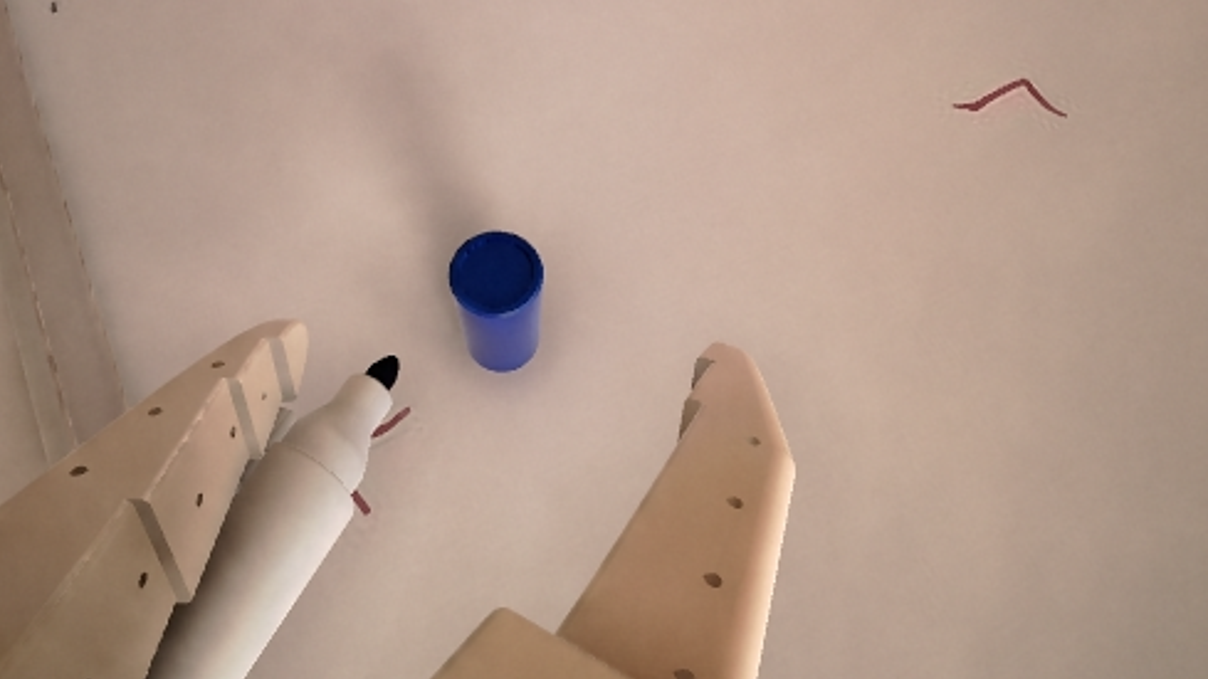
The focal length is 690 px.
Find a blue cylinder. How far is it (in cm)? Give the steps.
Pixel: (485, 304)
Edges: (455, 301), (540, 301)
Apparent span = 540 - 455 = 85 px
Physical span ≈ 1.5 cm
Distance from the camera = focal length · physical span / apparent span = 690 · 1.5 / 85 = 12.2 cm
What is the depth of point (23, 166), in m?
0.17
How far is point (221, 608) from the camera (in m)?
0.08
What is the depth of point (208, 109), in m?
0.17
